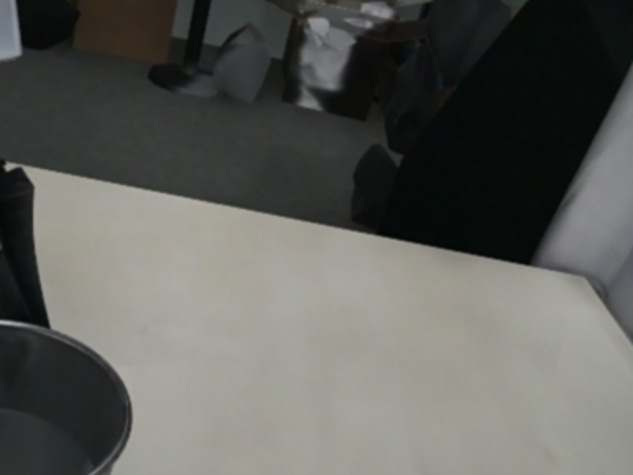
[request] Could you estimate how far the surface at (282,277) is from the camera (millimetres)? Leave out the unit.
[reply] 623
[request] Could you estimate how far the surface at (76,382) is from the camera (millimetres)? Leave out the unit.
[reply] 289
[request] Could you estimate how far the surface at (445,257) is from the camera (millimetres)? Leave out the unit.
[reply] 727
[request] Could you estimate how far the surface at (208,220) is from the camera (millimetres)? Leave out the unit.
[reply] 673
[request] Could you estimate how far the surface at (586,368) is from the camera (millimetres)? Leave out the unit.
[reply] 623
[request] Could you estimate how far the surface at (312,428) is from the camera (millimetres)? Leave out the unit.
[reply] 480
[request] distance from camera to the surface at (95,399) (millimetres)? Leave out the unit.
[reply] 284
